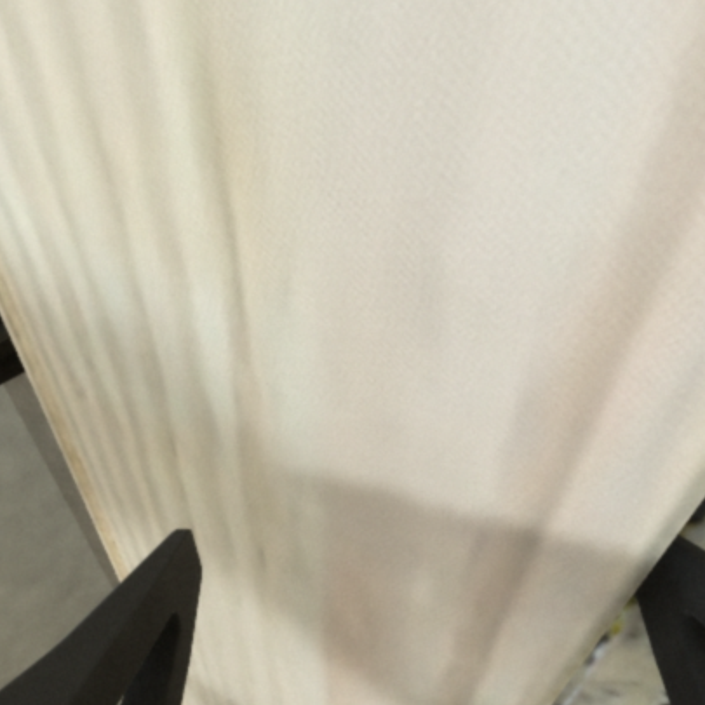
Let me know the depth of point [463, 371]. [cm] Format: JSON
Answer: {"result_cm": 8.6}
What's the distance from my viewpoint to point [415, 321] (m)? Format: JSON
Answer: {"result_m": 0.086}
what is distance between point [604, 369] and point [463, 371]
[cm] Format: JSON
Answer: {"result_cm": 2.2}
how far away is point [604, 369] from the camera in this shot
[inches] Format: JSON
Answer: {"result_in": 2.9}
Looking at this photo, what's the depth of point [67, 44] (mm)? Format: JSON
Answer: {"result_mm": 96}
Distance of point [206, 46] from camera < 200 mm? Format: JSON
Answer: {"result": true}
